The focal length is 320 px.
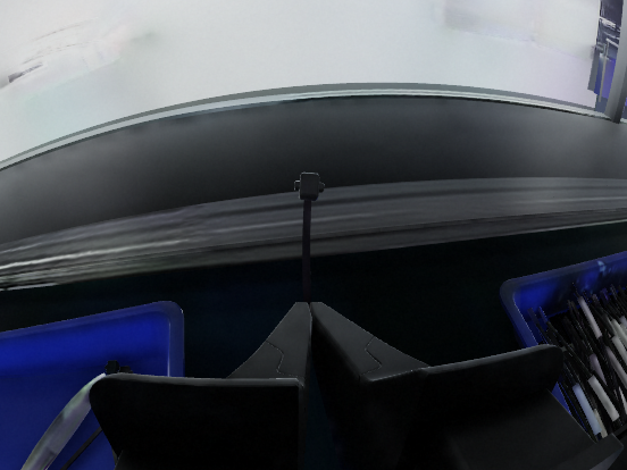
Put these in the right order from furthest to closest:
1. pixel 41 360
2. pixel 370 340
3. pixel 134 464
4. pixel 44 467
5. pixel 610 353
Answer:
1. pixel 41 360
2. pixel 610 353
3. pixel 44 467
4. pixel 370 340
5. pixel 134 464

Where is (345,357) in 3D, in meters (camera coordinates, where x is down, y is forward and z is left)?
(0.026, 0.065, -0.007)

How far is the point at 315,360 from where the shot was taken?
0.09 m

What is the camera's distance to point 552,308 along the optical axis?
174mm

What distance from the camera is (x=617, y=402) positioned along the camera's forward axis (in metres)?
0.10

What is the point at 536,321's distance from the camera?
6.02 inches

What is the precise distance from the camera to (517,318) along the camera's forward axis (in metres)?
0.15

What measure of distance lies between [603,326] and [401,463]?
20.1 centimetres

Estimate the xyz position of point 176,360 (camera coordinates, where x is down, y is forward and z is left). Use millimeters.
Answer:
(61, 137, 66)

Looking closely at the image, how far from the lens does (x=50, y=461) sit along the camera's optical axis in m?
0.10

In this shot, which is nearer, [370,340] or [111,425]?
[111,425]

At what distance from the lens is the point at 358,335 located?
0.250 ft

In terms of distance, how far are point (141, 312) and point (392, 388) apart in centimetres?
16.2

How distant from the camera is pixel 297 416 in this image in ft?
0.11

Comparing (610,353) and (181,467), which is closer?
(181,467)

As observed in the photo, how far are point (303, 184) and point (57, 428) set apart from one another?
0.18 metres

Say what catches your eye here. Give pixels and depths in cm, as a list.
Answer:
- grey pen [81, 408]: 12.6 cm

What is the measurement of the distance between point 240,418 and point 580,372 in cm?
19.5
